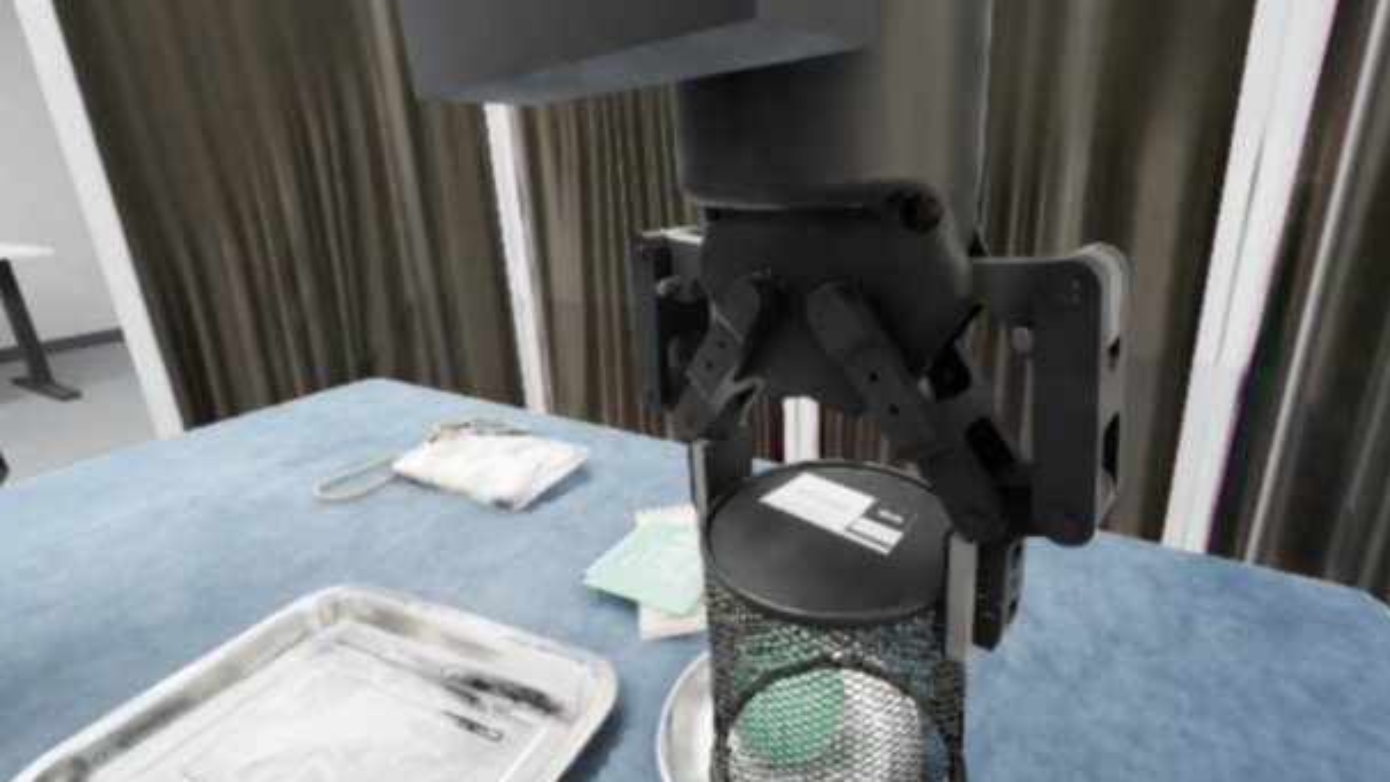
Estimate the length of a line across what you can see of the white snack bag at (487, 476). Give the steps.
Real span ≈ 6.9 cm
Edges: (483, 502), (494, 435)
Span in the image = √((494 - 483)² + (502 - 435)²) = 68 px
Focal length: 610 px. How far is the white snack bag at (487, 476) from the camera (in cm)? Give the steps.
Distance = focal length × real span / span in the image = 610 × 6.9 / 68 = 61.9 cm
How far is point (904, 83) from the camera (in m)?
0.116
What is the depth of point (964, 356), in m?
0.158
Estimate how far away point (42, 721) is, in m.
0.349
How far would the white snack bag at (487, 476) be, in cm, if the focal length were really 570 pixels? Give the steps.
Distance = focal length × real span / span in the image = 570 × 6.9 / 68 = 57.8 cm
